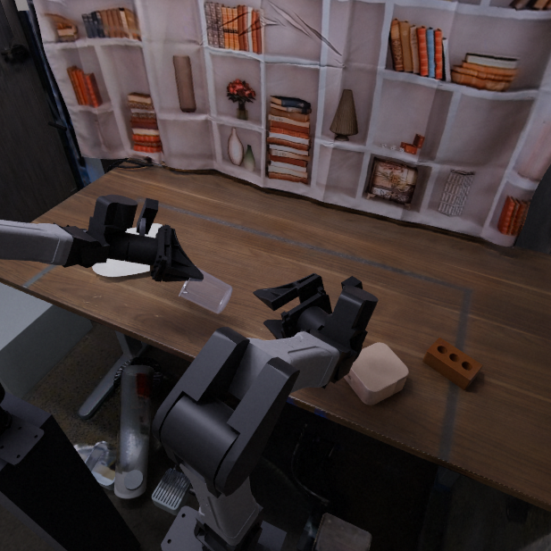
What's the depth to the orange brown block at (x=450, y=369)?
[A] 53.6 centimeters [B] 87.1 centimeters [C] 141.5 centimeters
Answer: [B]
What's the depth to point (x=232, y=101)?
[A] 197.5 centimeters [B] 127.0 centimeters
Answer: [B]
What's the depth to the pale box at (x=384, y=378)?
[A] 82.9 centimeters [B] 176.3 centimeters [C] 374.9 centimeters [D] 39.0 centimeters
Answer: [A]
What's the depth to point (x=162, y=447)?
[A] 110.6 centimeters [B] 165.2 centimeters
Answer: [B]
